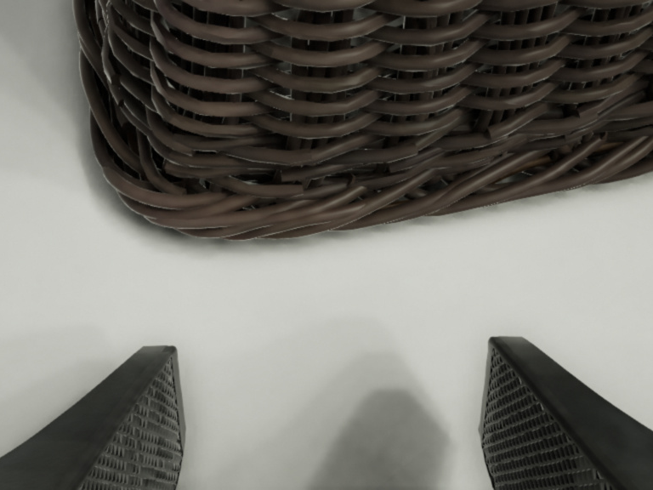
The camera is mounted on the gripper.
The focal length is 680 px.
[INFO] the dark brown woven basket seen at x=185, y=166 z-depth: 14.2 centimeters
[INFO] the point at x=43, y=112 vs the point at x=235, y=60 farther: The point at x=43, y=112
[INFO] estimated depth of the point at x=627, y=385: 14.4 centimeters
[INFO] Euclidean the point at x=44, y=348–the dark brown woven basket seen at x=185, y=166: 5.0 centimeters
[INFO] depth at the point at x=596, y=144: 15.7 centimeters
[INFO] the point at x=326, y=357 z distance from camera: 14.6 centimeters
